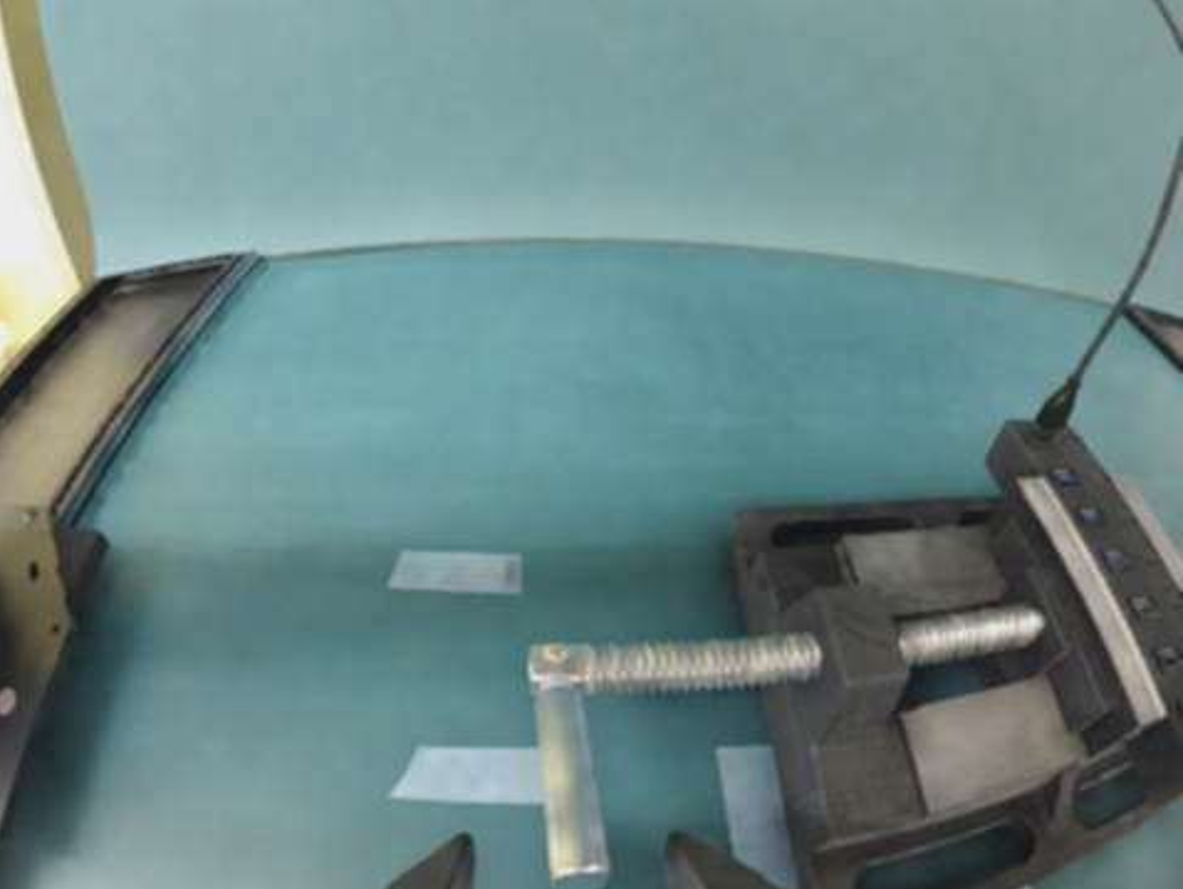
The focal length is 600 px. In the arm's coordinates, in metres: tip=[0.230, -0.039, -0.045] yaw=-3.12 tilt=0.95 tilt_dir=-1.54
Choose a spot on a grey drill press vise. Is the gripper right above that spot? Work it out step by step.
Grey drill press vise: at (941, 771)
Where the gripper would land: (567, 865)
Offset right in the image ≈ 0.104 m
Offset up in the image ≈ 0.008 m
Image right, in the arm's axes = (cos(yaw), sin(yaw)) = (cos(-3.12), sin(-3.12)) = (-1.000, -0.022)
Image up, in the arm's axes = (-sin(yaw), cos(yaw)) = (0.022, -1.000)
Move = offset right × image right + offset up × image up = 0.104 × (-1.000, -0.022) + 0.008 × (0.022, -1.000) = (-0.104, -0.010) m
Goal = tip + move = (0.230, -0.039) + (-0.104, -0.010) = (0.126, -0.049) m
Distance to move = √((-0.104)² + (-0.010)²) = 0.104 m
Lined up (within 0.02 m)? 0.104 ≥ 0.02, so no
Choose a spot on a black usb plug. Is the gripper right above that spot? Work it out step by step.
Black usb plug: at (1058, 412)
Where the gripper would land: (567, 865)
Offset right in the image ≈ 0.189 m
Offset up in the image ≈ 0.113 m
Image right, in the arm's axes = (cos(yaw), sin(yaw)) = (cos(-3.12), sin(-3.12)) = (-1.000, -0.022)
Image up, in the arm's axes = (-sin(yaw), cos(yaw)) = (0.022, -1.000)
Move = offset right × image right + offset up × image up = 0.189 × (-1.000, -0.022) + 0.113 × (0.022, -1.000) = (-0.187, -0.117) m
Goal = tip + move = (0.230, -0.039) + (-0.187, -0.117) = (0.043, -0.156) m
Distance to move = √((-0.187)² + (-0.117)²) = 0.221 m
Lined up (within 0.02 m)? 0.221 ≥ 0.02, so no
